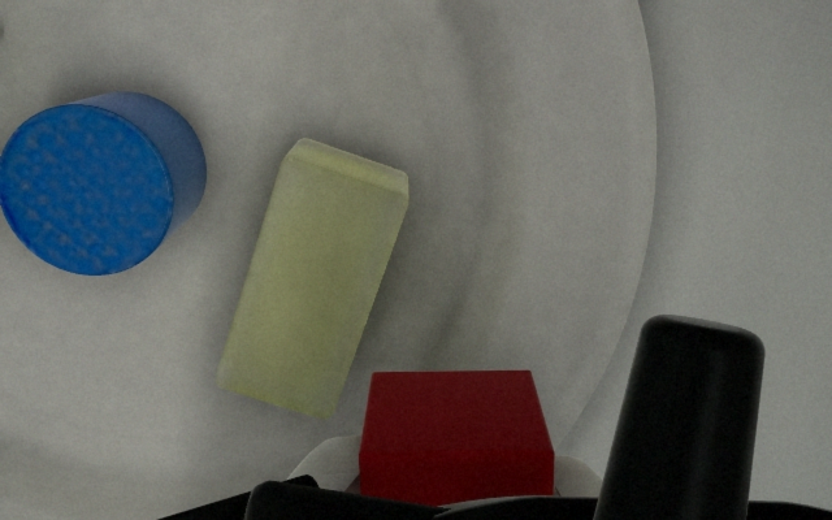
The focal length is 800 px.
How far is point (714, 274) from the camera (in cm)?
14.8
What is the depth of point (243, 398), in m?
0.15
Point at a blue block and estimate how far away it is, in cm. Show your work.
Location: (124, 161)
Edge pixels: (82, 100), (126, 270)
Size in the image = √((126 − 82)² + (270 − 100)²) = 176 px
Real size ≈ 2.5 cm
Distance from the camera = focal length × real size / size in the image = 800 × 2.5 / 176 = 11.4 cm
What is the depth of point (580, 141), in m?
0.13
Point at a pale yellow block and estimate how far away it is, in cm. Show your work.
Location: (313, 325)
Edge pixels: (276, 405), (353, 154)
Size in the image = √((353 − 276)² + (405 − 154)²) = 263 px
Real size ≈ 4.2 cm
Distance from the camera = focal length × real size / size in the image = 800 × 4.2 / 263 = 12.8 cm
